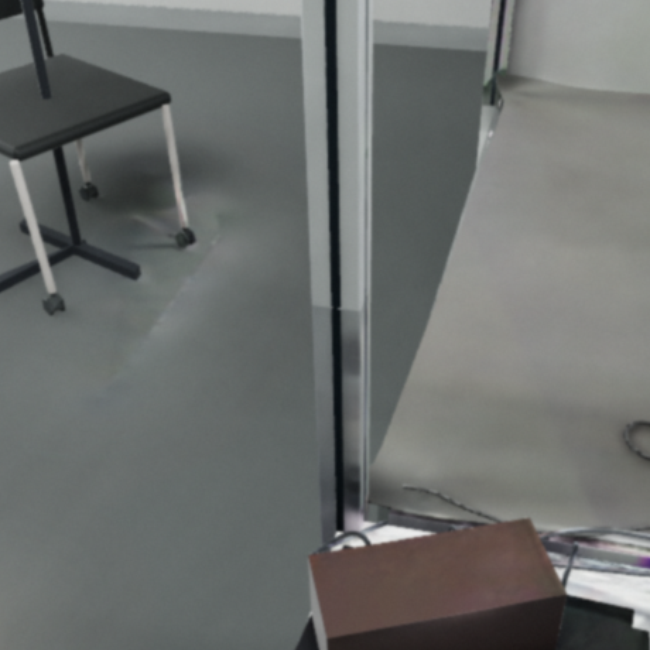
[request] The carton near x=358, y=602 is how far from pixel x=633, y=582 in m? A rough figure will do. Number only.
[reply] 0.3
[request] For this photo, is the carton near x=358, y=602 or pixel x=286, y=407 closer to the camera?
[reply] carton near x=358, y=602
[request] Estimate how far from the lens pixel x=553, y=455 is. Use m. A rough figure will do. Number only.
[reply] 1.0
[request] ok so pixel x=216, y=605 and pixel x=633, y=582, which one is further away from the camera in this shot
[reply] pixel x=216, y=605
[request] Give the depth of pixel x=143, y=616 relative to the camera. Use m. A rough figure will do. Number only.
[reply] 1.7
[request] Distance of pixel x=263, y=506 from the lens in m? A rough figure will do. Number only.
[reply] 1.9
